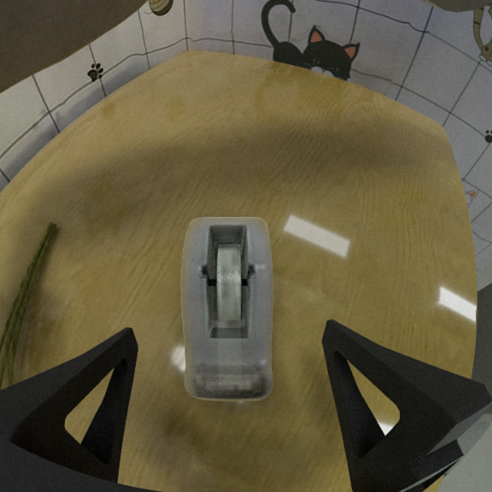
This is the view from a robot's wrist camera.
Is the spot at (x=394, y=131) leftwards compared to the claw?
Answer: no
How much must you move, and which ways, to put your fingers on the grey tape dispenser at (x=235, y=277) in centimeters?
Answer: right: 0.3 cm, then up: 1.7 cm, then forward: 2.5 cm
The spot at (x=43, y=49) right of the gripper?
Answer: no
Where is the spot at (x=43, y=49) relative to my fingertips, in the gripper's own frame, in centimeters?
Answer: left: 10.3 cm, then up: 14.9 cm, then forward: 3.8 cm
